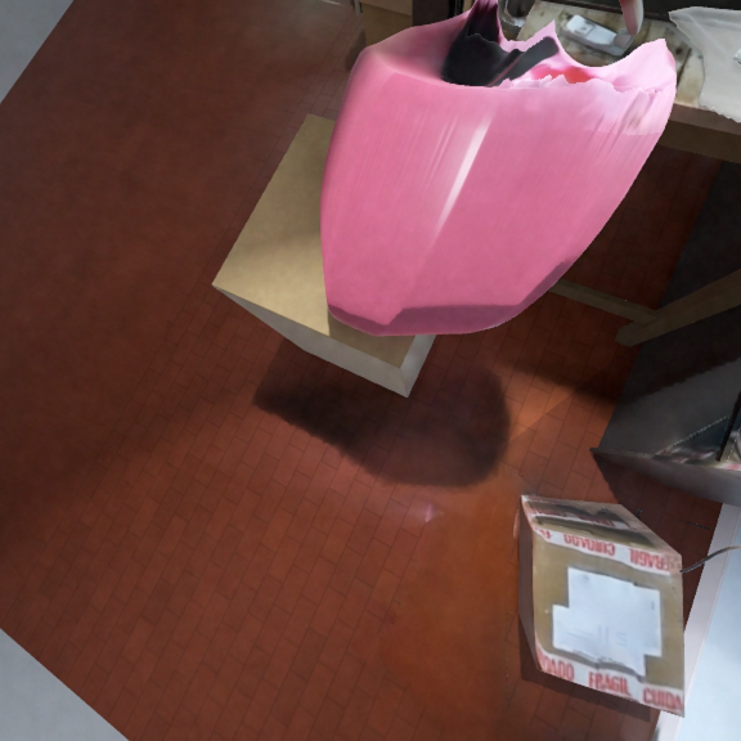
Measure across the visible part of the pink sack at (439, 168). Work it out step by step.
Real span ≈ 41.3 cm
Opposite edges: (329, 143), (615, 209)
Span in the image = sqrt((615 - 329)^2 + (209 - 143)^2) = 294 px
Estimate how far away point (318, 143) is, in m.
0.74
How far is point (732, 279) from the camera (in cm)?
72.3
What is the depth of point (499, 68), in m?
0.43
